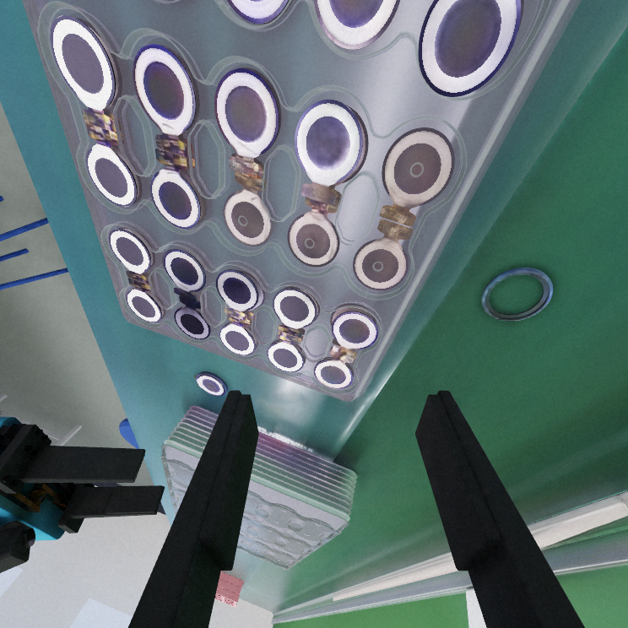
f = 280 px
[INFO] the white rimmed disc at (331, 144) vs the point at (494, 230) farther: point at (494, 230)
[INFO] the clear plastic tray at (244, 217) camera distance (meters): 0.23
[INFO] sensor-to-point at (493, 405) distance (meters): 0.30
[INFO] lens-to-point at (408, 555) distance (meters): 0.63
[INFO] camera range to the point at (588, 279) (meters): 0.21
[INFO] viewer distance to the point at (453, 468) (meters): 0.07
[INFO] the point at (613, 83) depth estimate (meters): 0.16
[INFO] the point at (482, 572) depth estimate (meters): 0.06
